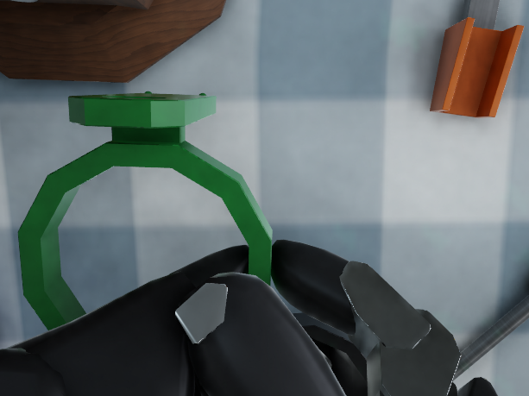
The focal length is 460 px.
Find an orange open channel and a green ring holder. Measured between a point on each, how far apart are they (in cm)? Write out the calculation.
Orange open channel: pixel (467, 82), depth ≈ 19.0 cm
Green ring holder: pixel (163, 122), depth ≈ 9.9 cm
Difference across the image ≈ 10.8 cm
Depth difference = 19.0 - 9.9 = 9.1 cm
Total distance = √(difference across the image² + depth difference²) = √(10.8² + 9.1²) = 14.1 cm
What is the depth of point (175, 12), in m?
0.176
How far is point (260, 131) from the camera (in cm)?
19.7
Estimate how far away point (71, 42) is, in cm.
17.3
